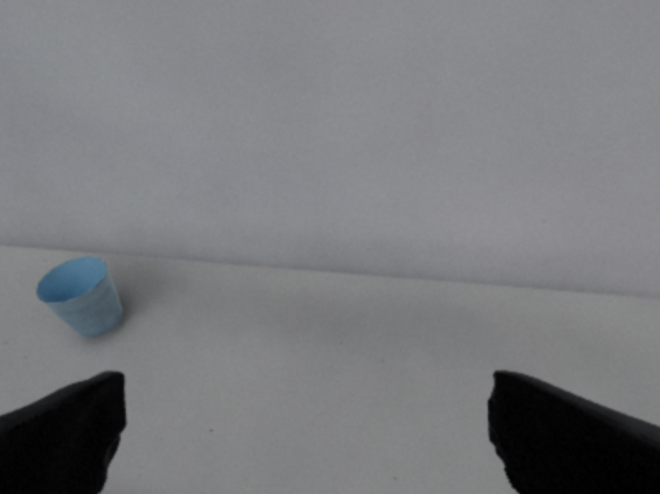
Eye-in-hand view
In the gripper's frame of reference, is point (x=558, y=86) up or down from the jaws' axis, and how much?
16.3 centimetres up.
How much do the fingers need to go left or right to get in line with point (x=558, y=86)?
23.0 centimetres right.
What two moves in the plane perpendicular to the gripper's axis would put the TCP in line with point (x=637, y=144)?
32.1 centimetres right, 11.4 centimetres up.
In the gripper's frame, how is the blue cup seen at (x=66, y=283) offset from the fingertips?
29.6 centimetres left, 4.1 centimetres down, 33.4 centimetres forward.
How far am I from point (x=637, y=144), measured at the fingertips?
42.0 centimetres.
